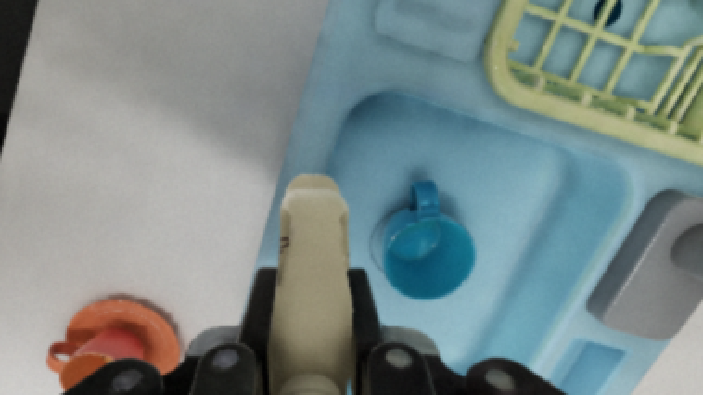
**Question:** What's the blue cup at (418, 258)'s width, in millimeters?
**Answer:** My estimate is 56mm.

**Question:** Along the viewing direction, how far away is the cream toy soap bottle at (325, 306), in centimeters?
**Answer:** Somewhere near 9.4cm.

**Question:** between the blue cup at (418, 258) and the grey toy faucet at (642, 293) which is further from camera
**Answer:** The farther one is the blue cup.

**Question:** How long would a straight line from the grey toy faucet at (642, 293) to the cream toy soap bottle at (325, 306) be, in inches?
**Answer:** My estimate is 8.8in.

